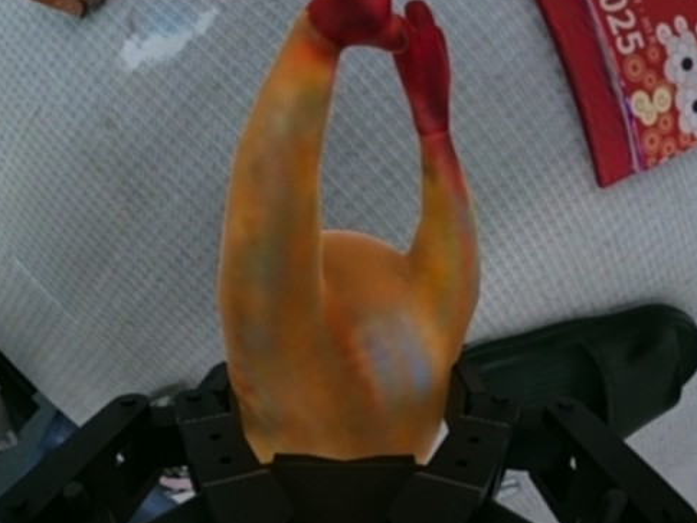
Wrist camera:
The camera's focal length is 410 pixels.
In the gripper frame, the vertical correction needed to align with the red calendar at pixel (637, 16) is twenty centimetres up.
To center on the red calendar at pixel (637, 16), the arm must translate right.
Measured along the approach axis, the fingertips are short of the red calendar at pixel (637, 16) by eight centimetres.
